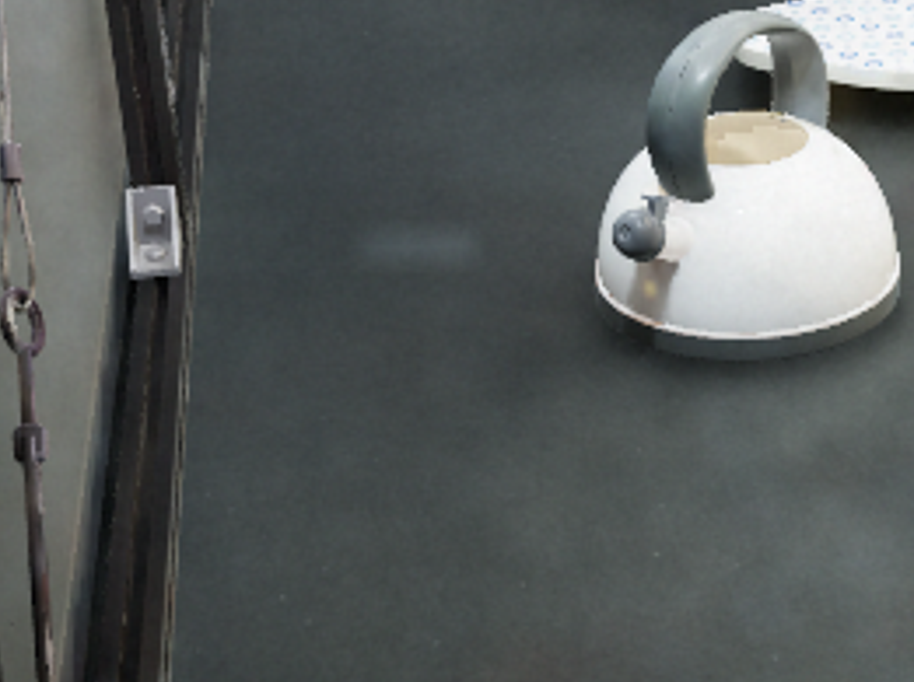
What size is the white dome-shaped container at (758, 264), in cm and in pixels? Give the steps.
Actual size ≈ 13.6 cm
Opposite edges: (747, 10), (747, 359)
Size in the image = 359 - 10 = 349 px
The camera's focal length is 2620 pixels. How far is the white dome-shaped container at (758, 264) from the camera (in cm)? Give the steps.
Distance from the camera = focal length * actual size / size in the image = 2620 * 13.6 / 349 = 102.1 cm
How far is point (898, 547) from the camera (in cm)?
90.1
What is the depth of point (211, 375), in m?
1.024
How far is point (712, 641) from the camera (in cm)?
85.3
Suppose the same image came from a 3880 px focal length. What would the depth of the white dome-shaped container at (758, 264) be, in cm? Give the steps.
Distance from the camera = focal length * actual size / size in the image = 3880 * 13.6 / 349 = 151.2 cm
